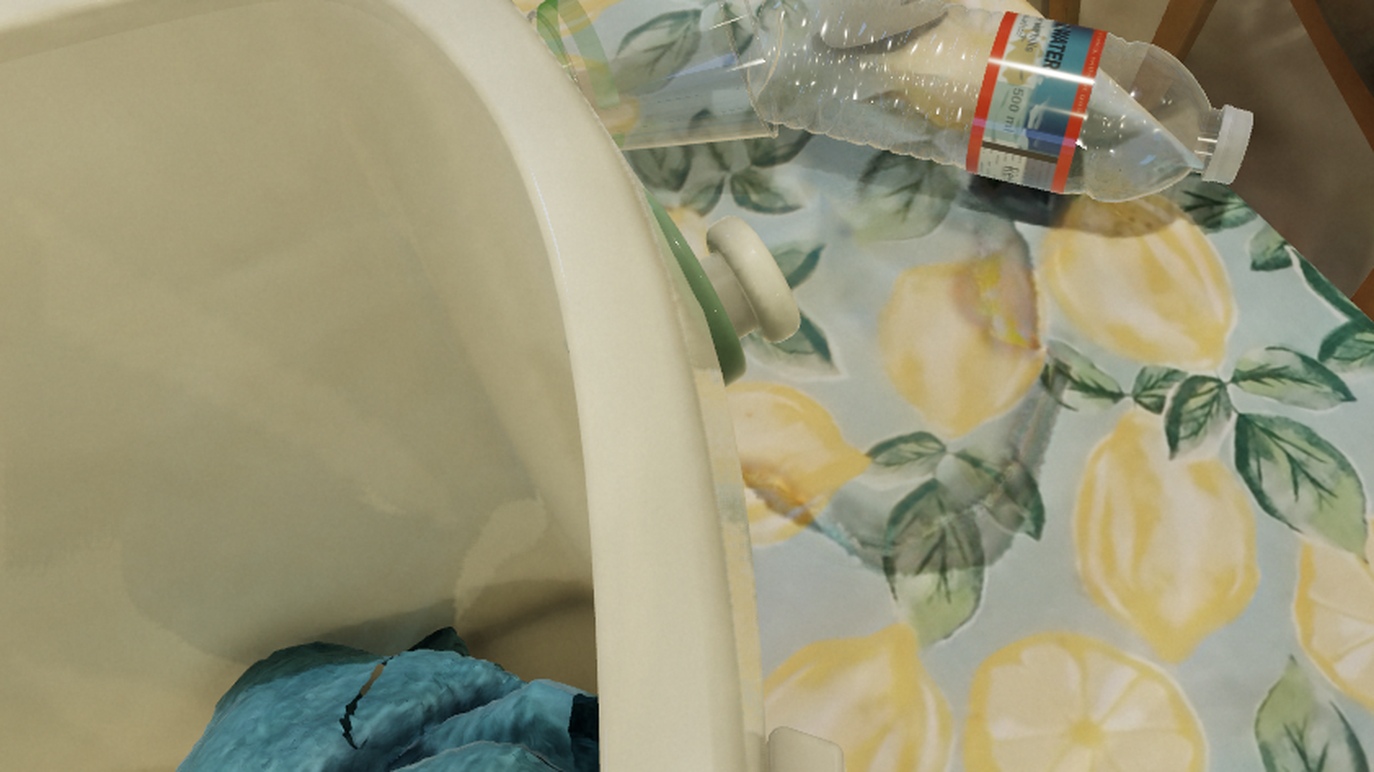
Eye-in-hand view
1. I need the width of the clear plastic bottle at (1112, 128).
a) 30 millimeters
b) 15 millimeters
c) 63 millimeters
c) 63 millimeters
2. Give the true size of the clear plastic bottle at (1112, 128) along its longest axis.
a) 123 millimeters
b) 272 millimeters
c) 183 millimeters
c) 183 millimeters
